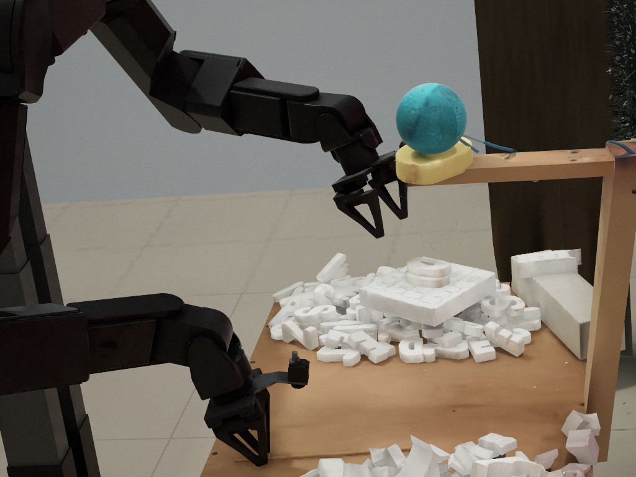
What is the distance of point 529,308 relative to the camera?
2.03m

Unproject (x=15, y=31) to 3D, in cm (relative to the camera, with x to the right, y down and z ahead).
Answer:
(-32.6, -22.3, 147.7)

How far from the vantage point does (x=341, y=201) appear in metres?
2.01

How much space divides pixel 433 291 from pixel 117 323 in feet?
1.81

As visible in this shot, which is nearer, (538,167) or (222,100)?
(538,167)

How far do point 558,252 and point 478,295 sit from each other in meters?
0.15

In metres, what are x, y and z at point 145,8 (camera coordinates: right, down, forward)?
(-0.251, -0.334, 1.987)

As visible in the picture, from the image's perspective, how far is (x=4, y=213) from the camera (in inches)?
59.78

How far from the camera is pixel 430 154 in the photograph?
1.66 metres

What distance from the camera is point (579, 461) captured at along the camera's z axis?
65.20 inches

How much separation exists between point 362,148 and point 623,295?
49.3 cm

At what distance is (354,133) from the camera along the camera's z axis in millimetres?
2048

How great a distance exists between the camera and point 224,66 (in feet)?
7.01

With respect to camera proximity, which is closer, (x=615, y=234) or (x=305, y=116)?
(x=615, y=234)

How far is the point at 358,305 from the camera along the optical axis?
81.26 inches

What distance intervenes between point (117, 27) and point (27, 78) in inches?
18.71

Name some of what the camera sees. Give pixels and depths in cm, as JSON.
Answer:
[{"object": "turquoise ball", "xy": [420, 123], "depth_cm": 161.6}, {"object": "large white foam slab", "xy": [387, 290], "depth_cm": 201.5}]

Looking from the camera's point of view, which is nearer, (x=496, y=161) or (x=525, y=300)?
(x=496, y=161)
